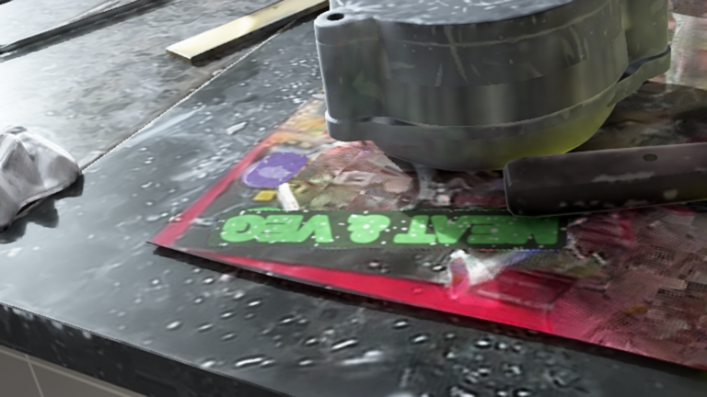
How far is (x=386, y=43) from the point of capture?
1.216 feet

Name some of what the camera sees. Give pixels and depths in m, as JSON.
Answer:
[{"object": "dark grey instrument", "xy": [5, 49], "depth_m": 0.559}, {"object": "knife", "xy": [622, 189], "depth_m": 0.348}, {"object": "yellow strip", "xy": [237, 27], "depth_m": 0.541}]

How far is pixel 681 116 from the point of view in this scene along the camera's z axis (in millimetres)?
405

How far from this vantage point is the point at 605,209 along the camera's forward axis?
0.353 metres

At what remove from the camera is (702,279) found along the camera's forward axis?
1.051 ft

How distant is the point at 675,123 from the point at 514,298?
0.120m

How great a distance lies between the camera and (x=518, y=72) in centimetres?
36.0

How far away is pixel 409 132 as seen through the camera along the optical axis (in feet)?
1.245

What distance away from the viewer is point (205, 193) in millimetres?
405

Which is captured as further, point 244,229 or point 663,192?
point 244,229

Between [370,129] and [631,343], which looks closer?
[631,343]

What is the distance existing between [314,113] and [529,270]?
0.146 metres

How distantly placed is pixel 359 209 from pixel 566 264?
8.0 cm

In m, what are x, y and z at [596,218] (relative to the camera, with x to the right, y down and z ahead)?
(0.081, 0.007, 0.355)

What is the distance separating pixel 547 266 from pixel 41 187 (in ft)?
0.680

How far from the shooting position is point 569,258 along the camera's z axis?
0.338m

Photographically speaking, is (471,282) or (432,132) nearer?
(471,282)

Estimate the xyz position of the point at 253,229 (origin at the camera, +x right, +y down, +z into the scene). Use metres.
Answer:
(-0.035, 0.011, 0.379)
